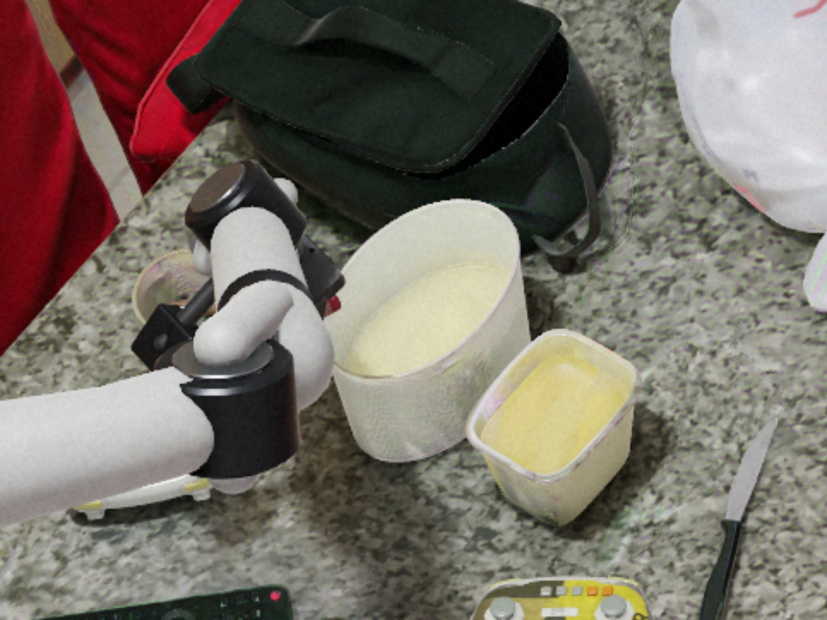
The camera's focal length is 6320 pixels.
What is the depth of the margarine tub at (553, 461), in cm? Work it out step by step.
True size ≈ 12.7 cm
Edges: (501, 489), (617, 354)
Apparent size = sqrt((617 - 501)^2 + (489 - 354)^2) = 178 px
Distance from the camera = focal length * true size / apparent size = 6320 * 12.7 / 178 = 450.9 cm
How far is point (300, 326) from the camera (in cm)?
398.5
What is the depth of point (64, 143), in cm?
478.3
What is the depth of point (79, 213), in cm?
483.1
